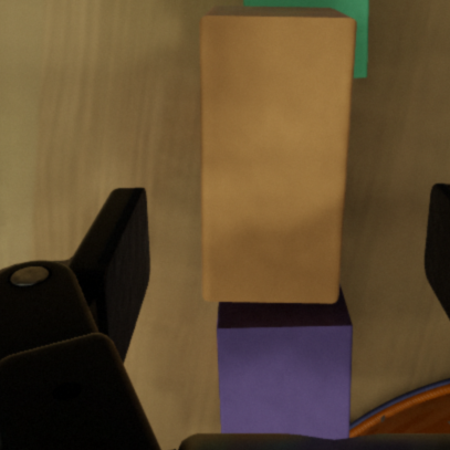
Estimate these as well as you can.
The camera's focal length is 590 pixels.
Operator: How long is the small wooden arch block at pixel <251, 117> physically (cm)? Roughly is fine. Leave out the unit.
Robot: 8
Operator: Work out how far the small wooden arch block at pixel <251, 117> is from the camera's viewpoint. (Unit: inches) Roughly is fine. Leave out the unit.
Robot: 6
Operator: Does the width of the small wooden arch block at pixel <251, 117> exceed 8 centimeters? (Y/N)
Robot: N
